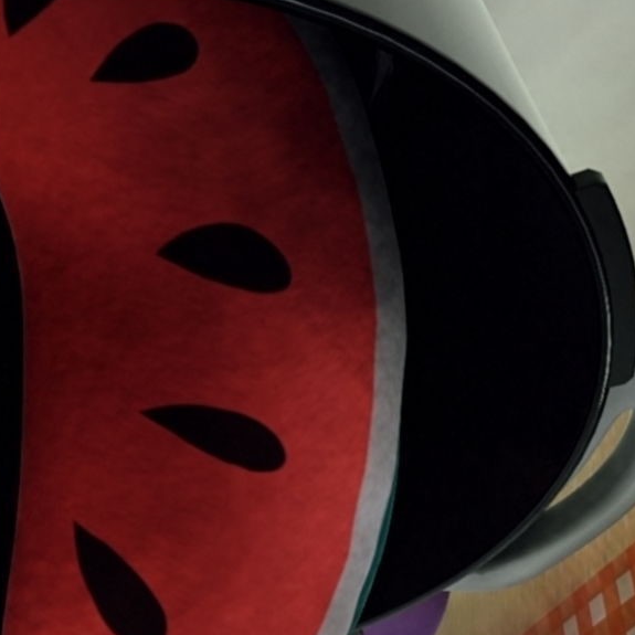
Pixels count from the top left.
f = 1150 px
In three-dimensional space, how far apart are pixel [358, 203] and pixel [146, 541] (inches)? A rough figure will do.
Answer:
2
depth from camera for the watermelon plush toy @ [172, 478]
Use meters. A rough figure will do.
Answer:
0.13
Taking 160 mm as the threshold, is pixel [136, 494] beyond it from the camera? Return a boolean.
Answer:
False
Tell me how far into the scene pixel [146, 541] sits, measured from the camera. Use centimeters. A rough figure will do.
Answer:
13
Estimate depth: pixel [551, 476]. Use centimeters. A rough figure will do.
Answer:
14
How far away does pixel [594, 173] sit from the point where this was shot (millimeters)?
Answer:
106
